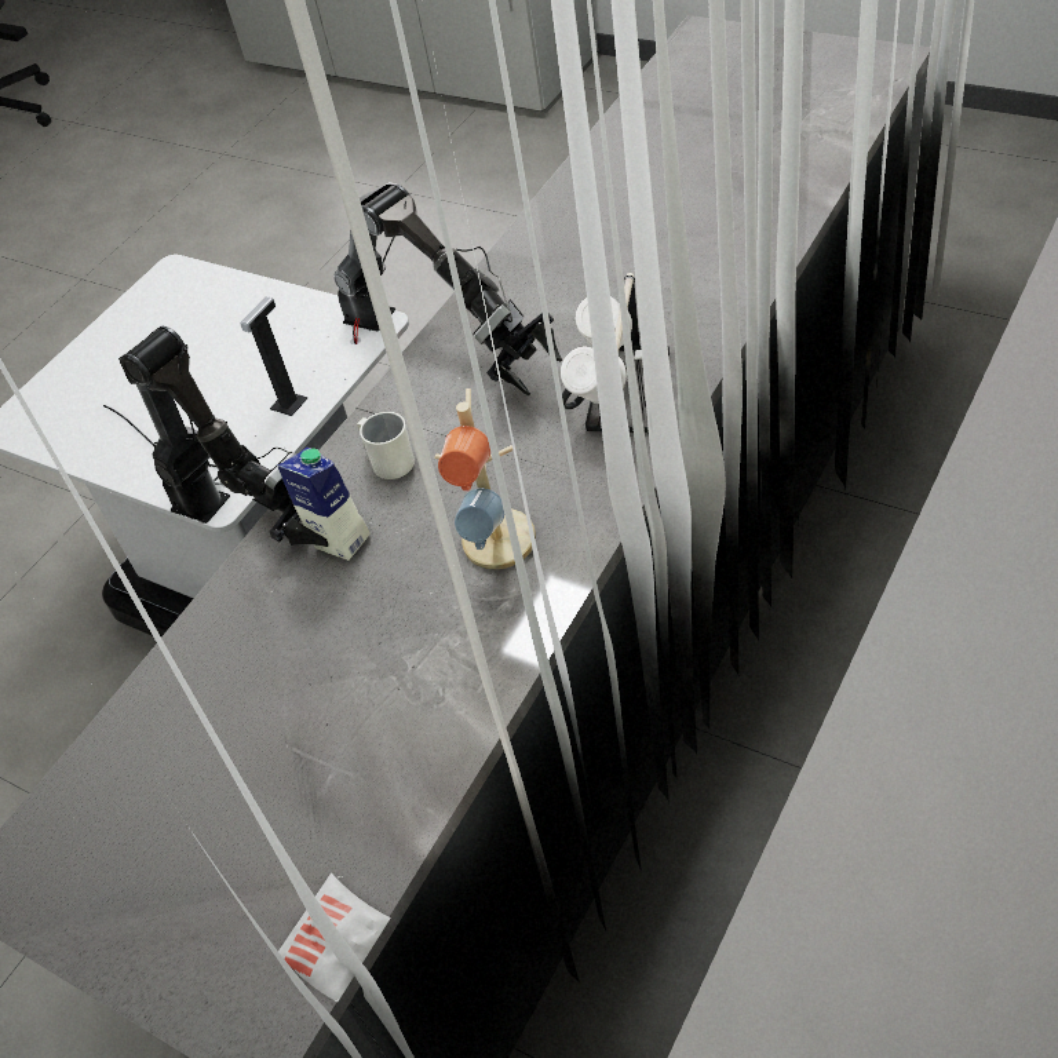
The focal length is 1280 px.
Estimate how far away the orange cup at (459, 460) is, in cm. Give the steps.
Actual size ≈ 9.5 cm
Edge pixels: (446, 482), (478, 429)
Size in pixels = √((478 - 446)² + (482 - 429)²) = 62 px
Distance from the camera = focal length × actual size / size in pixels = 1280 × 9.5 / 62 = 196.1 cm
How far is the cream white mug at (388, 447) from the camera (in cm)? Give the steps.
Actual size ≈ 12.3 cm
Edge pixels: (377, 413), (398, 477)
Size in pixels = √((398 - 377)² + (477 - 413)²) = 67 px
Distance from the camera = focal length × actual size / size in pixels = 1280 × 12.3 / 67 = 235.0 cm
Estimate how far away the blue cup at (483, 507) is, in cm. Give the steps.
Actual size ≈ 9.5 cm
Edge pixels: (463, 538), (495, 491)
Size in pixels = √((495 - 463)² + (538 - 491)²) = 57 px
Distance from the camera = focal length × actual size / size in pixels = 1280 × 9.5 / 57 = 213.3 cm
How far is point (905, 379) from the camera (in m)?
3.521
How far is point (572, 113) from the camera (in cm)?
152.5
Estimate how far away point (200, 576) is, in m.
3.023
